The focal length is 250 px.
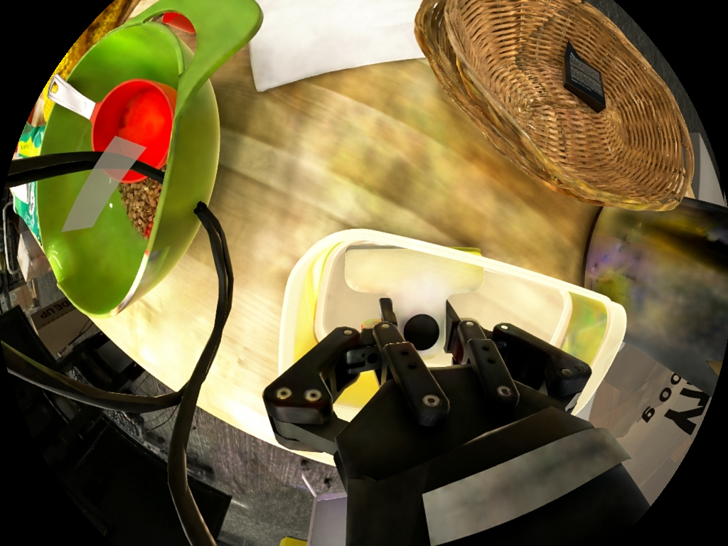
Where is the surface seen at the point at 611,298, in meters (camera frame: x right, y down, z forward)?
(0.202, 0.021, 0.138)

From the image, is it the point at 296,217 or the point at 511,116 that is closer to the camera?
the point at 511,116

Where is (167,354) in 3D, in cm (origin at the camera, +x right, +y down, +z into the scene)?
(-20.9, 8.7, 20.5)

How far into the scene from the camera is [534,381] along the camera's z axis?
3.92 inches

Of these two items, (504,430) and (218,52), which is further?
(218,52)

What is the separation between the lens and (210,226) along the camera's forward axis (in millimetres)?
115

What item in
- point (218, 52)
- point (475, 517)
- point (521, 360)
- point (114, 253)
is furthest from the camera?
point (114, 253)

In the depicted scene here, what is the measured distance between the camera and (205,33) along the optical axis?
0.198 ft

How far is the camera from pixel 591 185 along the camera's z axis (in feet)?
0.294

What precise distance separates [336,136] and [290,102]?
0.143 feet

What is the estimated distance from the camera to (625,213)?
124 millimetres

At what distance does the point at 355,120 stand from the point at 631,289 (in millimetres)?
238

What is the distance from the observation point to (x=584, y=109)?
4.56 inches

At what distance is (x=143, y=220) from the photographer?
0.155m

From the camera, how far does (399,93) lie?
142 mm

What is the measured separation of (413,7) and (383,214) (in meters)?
0.173

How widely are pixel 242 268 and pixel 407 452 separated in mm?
168

